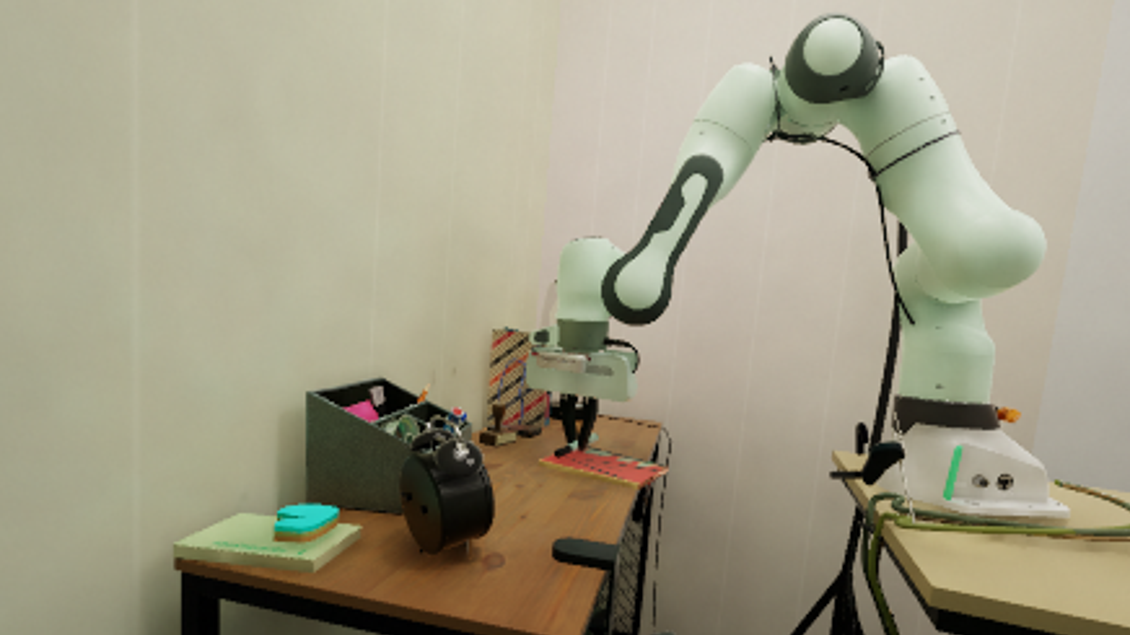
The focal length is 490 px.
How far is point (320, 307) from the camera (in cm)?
60.3
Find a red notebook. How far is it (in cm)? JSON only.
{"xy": [581, 462], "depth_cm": 81.5}
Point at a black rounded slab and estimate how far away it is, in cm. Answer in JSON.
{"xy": [589, 550], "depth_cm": 48.8}
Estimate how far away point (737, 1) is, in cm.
125.5
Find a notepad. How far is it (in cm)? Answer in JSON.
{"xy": [242, 548], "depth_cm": 42.7}
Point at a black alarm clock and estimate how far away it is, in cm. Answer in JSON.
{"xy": [454, 478], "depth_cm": 44.9}
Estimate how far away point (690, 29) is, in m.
1.281
